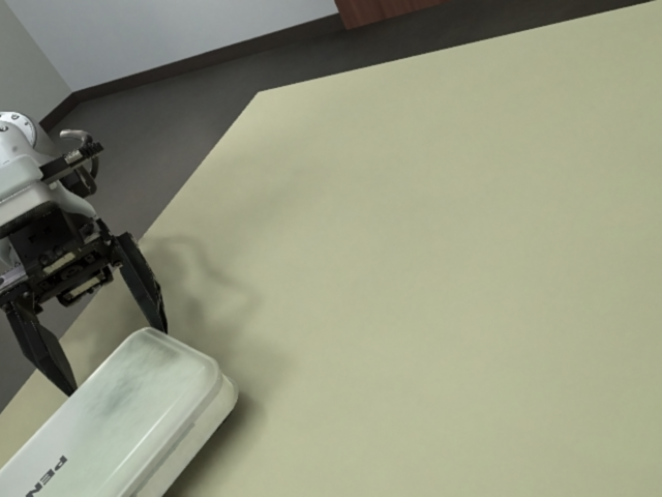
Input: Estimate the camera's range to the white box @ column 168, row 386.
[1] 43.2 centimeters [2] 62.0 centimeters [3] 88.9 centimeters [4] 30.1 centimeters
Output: 4
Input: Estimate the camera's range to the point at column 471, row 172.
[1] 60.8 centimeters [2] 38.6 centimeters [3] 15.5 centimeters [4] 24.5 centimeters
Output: 2
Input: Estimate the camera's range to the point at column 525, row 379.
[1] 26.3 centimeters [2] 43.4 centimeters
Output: 1
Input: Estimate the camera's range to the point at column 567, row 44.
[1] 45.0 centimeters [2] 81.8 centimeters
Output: 1
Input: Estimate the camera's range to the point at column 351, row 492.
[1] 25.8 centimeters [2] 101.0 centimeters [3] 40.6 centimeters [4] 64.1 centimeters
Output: 1
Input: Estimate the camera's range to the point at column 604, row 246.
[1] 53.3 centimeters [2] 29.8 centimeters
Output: 2
